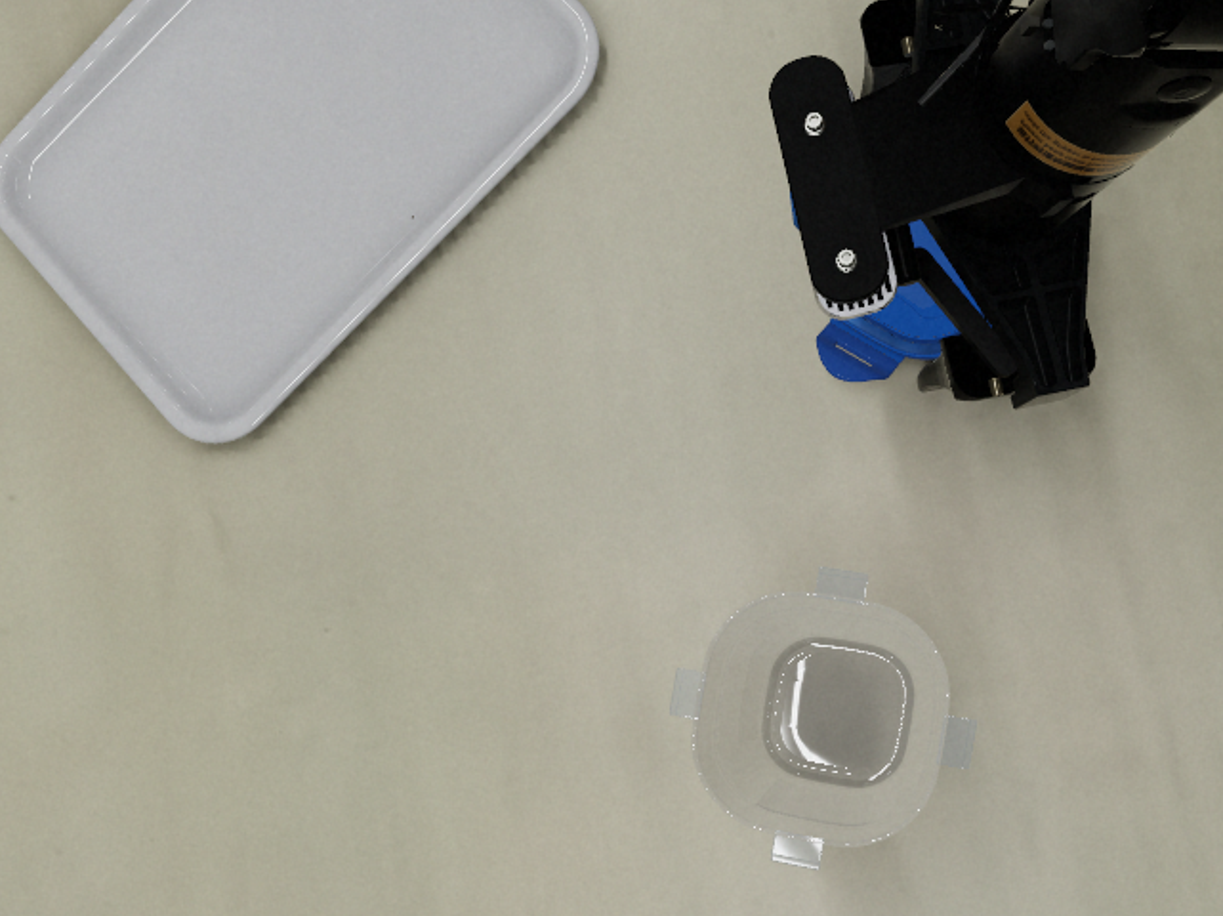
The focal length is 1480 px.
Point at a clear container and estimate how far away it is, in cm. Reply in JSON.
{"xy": [855, 726], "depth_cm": 59.7}
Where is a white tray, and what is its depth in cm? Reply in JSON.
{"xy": [317, 157], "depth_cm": 67.2}
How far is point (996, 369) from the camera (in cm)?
51.2
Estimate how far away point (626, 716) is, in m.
0.62
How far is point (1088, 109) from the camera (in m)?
0.42
